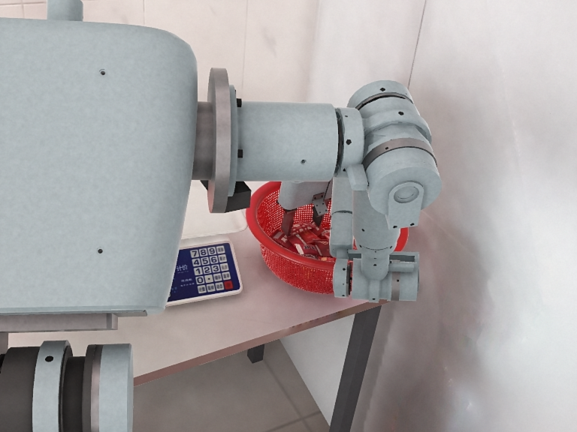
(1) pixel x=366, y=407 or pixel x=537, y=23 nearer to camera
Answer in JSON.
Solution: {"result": "pixel x=537, y=23"}
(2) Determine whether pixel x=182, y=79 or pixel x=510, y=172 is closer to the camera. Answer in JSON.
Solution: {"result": "pixel x=182, y=79"}
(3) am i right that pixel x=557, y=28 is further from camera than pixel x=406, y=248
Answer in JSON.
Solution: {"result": false}
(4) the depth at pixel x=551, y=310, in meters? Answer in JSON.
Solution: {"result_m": 1.197}
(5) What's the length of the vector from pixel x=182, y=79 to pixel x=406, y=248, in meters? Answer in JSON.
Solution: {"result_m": 0.933}
